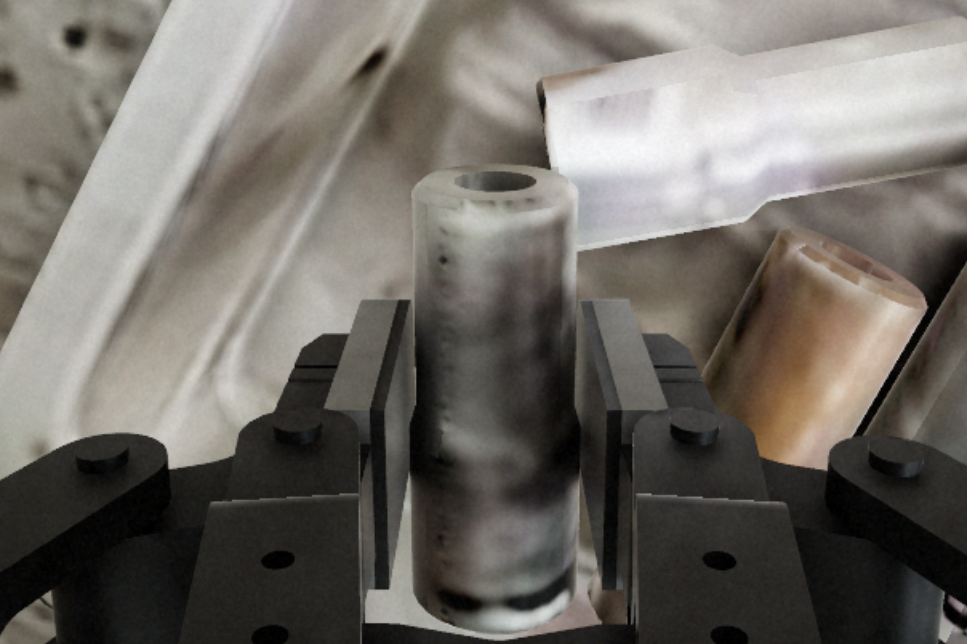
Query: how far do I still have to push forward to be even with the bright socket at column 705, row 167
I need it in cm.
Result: Only counting the approach direction, the bright socket at column 705, row 167 is forward of the fingertip plane by 1.1 cm.
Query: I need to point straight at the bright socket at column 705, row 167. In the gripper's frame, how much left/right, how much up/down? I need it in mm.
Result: The sideways and vertical offset from the gripper's axis to the bright socket at column 705, row 167 is 29 mm right and 28 mm up.
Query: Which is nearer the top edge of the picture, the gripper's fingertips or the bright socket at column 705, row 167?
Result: The bright socket at column 705, row 167 is nearer the top of the picture than the gripper's fingertips.
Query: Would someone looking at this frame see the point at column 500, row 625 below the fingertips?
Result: Yes.
